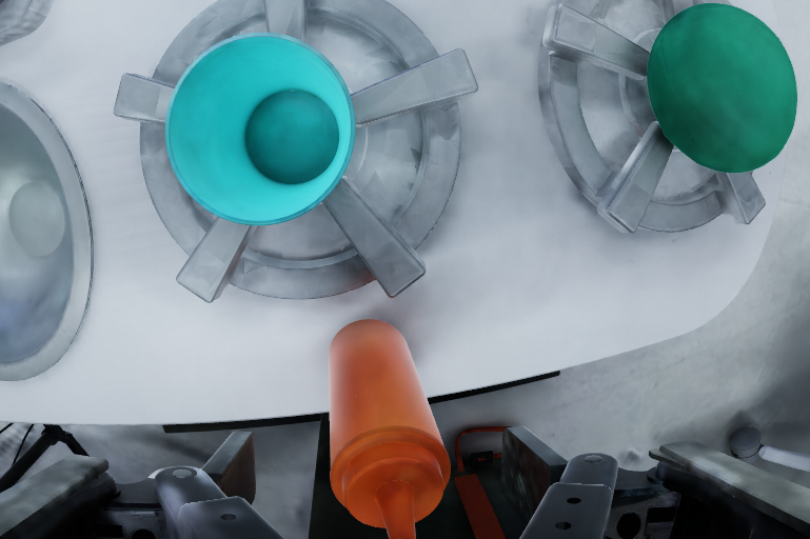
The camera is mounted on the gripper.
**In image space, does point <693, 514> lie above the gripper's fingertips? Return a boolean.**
False

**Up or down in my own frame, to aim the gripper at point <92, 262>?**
up

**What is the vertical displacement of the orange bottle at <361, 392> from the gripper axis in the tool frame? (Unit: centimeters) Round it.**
2 up

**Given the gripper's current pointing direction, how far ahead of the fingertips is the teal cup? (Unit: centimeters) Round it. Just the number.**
1

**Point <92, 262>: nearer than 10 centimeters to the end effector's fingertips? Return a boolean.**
False

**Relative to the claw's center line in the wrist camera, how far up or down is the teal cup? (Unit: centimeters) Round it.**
12 up

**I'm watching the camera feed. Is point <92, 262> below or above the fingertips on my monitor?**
Above

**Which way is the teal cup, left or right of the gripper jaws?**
left

